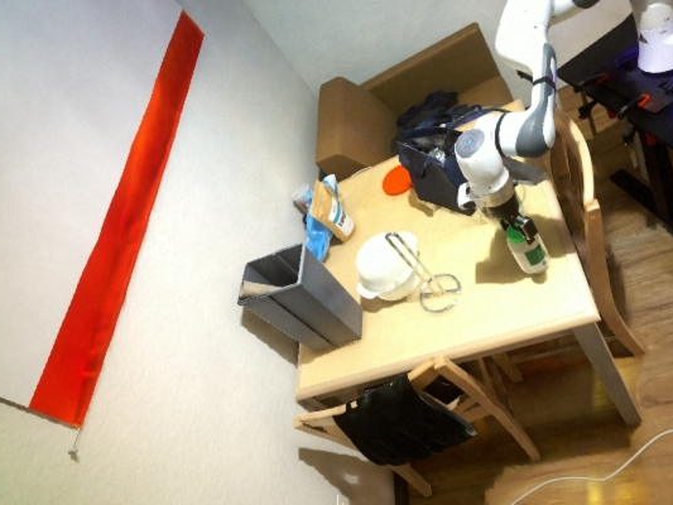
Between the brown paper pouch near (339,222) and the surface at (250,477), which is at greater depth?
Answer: My answer is the brown paper pouch near (339,222).
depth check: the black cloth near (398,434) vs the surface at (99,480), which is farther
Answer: the black cloth near (398,434)
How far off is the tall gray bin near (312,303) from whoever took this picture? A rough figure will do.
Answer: 1.5 m or so.
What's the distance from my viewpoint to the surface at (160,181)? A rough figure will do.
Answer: Around 1.5 m.
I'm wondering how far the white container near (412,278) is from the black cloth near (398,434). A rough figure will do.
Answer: Straight line: 0.5 m.
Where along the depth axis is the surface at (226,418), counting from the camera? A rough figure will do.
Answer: Roughly 1.4 m from the viewpoint.
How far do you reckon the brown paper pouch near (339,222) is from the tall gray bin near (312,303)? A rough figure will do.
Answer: The distance is about 0.5 m.
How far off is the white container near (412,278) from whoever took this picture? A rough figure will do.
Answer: 1.6 m, roughly.
